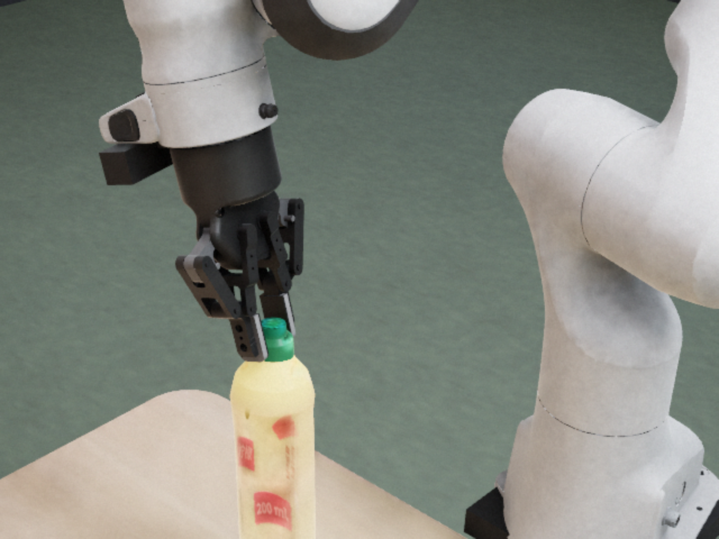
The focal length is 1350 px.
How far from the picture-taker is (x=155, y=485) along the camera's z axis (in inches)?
49.78

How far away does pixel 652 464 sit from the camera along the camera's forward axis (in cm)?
112.5

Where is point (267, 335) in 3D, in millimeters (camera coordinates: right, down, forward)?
(-69, 49, 1016)

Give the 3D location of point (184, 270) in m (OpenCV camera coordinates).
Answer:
(-0.123, 0.000, 0.957)

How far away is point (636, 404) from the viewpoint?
3.543ft

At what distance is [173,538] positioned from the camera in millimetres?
1201

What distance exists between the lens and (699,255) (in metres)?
0.942

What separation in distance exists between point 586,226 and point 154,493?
1.614 ft

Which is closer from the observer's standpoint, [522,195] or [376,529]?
[522,195]

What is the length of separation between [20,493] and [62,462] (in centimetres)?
5.7

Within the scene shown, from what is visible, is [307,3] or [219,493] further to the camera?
[219,493]

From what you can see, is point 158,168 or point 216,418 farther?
point 216,418

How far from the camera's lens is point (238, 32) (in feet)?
3.052

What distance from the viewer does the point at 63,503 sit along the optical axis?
48.67 inches

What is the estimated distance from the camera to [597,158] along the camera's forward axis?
3.321 ft

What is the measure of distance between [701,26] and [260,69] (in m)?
0.327

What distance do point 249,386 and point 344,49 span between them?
0.284m
